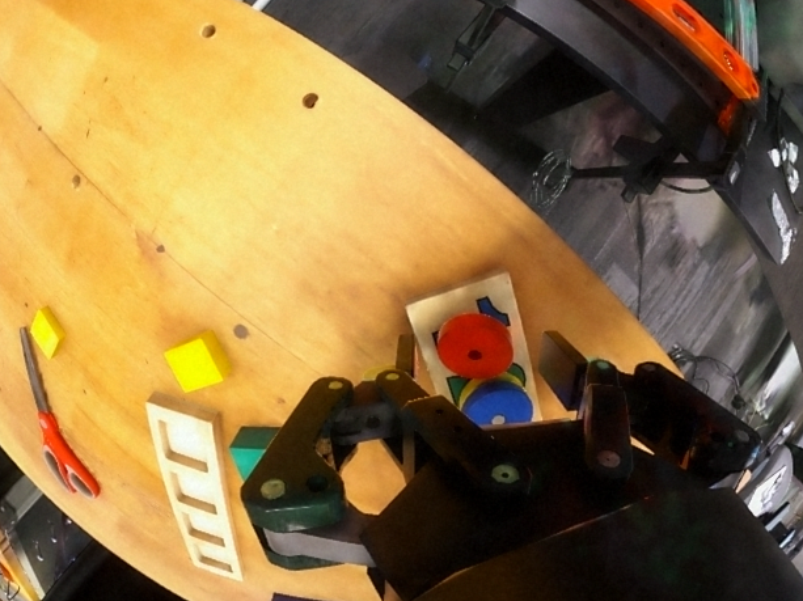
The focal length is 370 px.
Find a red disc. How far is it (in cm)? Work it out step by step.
Location: (482, 348)
Edges: (437, 346), (513, 346)
Apparent size = 513 - 437 = 76 px
Physical size ≈ 3.5 cm
Depth = focal length × physical size / apparent size = 370 × 3.5 / 76 = 17.0 cm
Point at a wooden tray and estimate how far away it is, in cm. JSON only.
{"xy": [191, 464], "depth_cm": 21.3}
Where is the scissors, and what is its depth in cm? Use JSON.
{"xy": [55, 440], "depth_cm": 21.6}
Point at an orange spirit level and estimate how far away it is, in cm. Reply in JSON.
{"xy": [676, 25], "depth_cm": 17.3}
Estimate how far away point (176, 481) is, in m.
0.22
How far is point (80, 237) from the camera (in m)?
0.18
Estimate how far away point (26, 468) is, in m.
0.26
